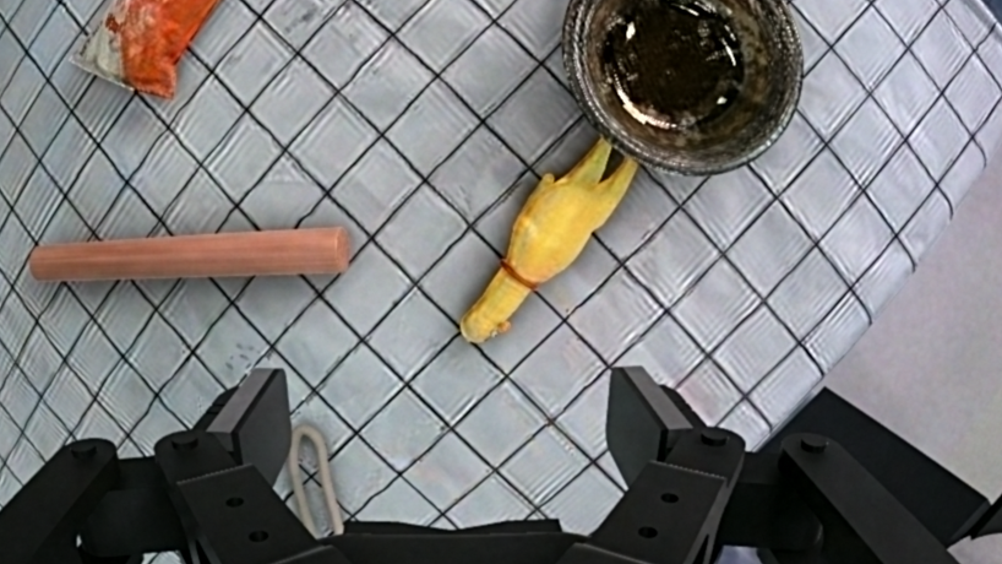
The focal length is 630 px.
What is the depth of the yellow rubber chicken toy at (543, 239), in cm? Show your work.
True span ≈ 13.2 cm
Endpoints: (467, 341), (609, 151)
Apparent span = √((609 − 467)² + (341 − 151)²) = 237 px
Distance = focal length × true span ÷ apparent span = 630 × 13.2 ÷ 237 = 35.1 cm
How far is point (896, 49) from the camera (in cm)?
31.7
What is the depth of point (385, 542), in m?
0.079
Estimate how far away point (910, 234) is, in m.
0.329
